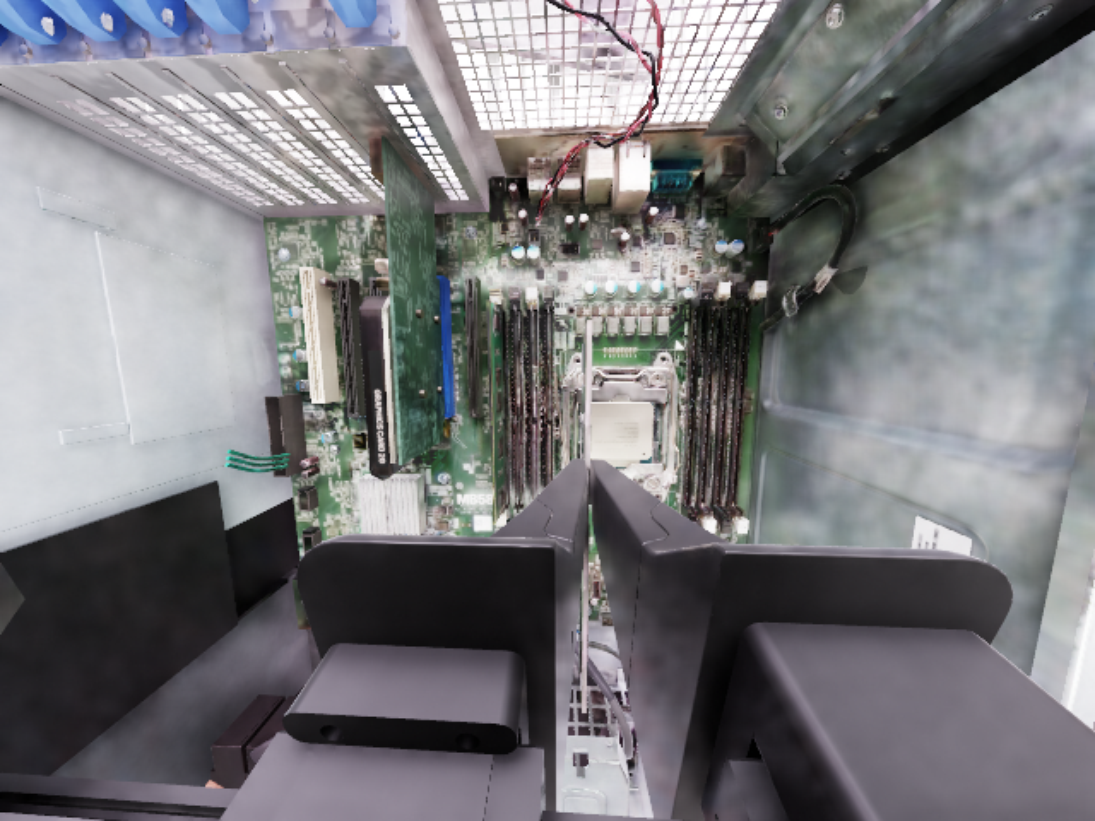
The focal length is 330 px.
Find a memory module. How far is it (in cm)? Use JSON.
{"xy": [498, 484], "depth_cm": 21.3}
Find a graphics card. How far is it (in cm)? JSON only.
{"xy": [413, 283], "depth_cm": 17.2}
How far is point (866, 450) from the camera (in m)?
0.144
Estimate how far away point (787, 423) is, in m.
0.194
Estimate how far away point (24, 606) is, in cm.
12.3
